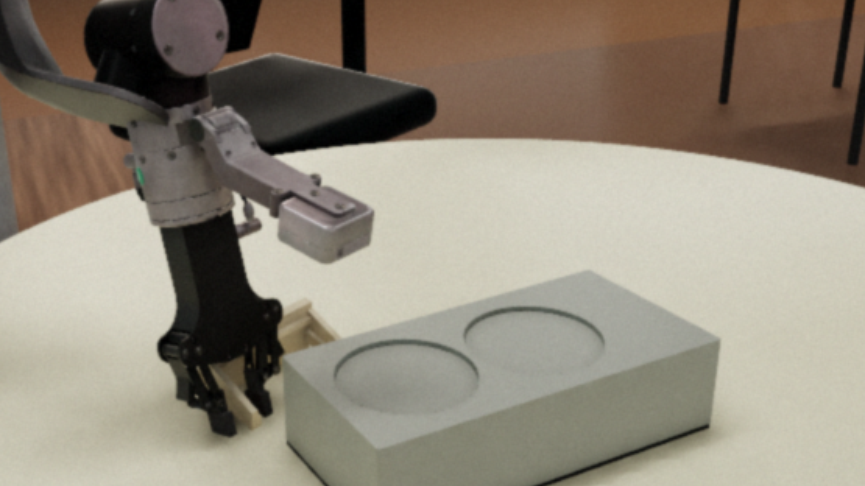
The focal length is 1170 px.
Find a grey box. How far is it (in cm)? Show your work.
Location: (532, 412)
Opposite edges: (300, 458), (721, 340)
Apparent size = √((721 − 300)² + (458 − 340)²) = 437 px
Real size ≈ 27.6 cm
Distance = focal length × real size / apparent size = 1170 × 27.6 / 437 = 73.9 cm
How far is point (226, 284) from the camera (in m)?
0.770
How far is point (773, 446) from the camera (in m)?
0.751
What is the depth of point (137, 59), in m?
0.714
